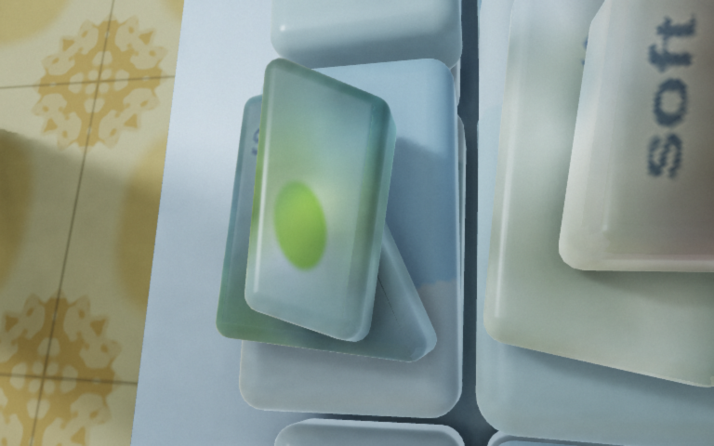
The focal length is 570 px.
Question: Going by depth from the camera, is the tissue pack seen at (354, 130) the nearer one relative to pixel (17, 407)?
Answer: yes

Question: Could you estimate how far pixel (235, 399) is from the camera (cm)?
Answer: 34.5cm

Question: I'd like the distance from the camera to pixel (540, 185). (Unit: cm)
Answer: 15.2cm

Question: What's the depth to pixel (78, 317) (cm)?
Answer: 53.4cm

